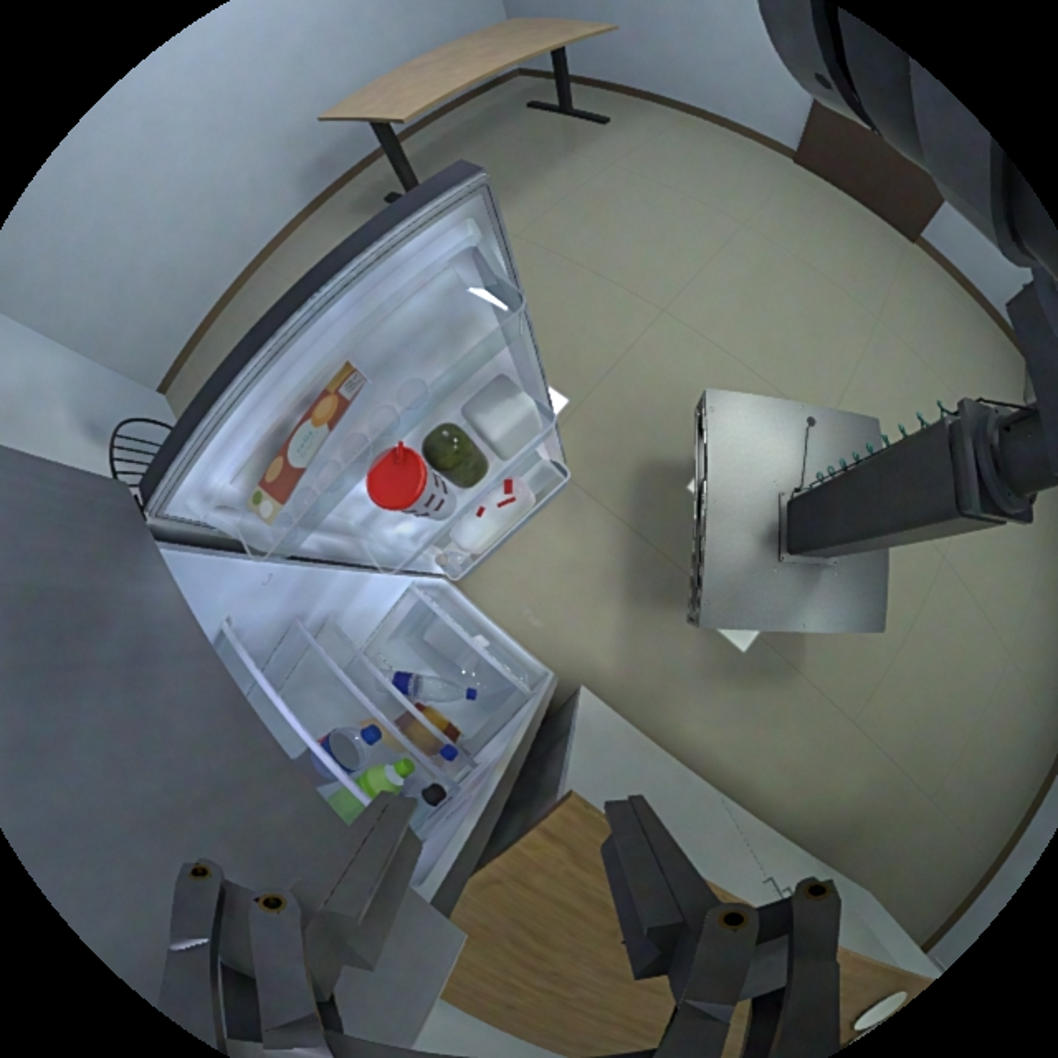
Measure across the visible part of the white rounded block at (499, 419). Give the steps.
Physical size ≈ 10.7 cm
Edge pixels: (479, 438), (527, 395)
Size in pixels = √((527 − 479)² + (438 − 395)²) = 64 px
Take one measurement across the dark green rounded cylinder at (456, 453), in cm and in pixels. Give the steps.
Physical size ≈ 7.2 cm
Edge pixels: (438, 472), (470, 440)
Size in pixels = √((470 − 438)² + (472 − 440)²) = 45 px
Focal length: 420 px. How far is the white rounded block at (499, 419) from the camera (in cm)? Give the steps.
Distance = focal length × physical size / size in pixels = 420 × 10.7 / 64 = 70.2 cm
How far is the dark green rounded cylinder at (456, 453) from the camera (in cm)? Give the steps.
Distance = focal length × physical size / size in pixels = 420 × 7.2 / 45 = 67.2 cm
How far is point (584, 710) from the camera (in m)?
1.032
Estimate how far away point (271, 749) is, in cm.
23.3
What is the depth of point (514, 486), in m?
1.058
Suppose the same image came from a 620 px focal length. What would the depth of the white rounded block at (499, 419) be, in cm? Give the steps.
Distance = focal length × physical size / size in pixels = 620 × 10.7 / 64 = 103.7 cm
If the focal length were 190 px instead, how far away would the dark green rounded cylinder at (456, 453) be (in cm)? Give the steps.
Distance = focal length × physical size / size in pixels = 190 × 7.2 / 45 = 30.4 cm
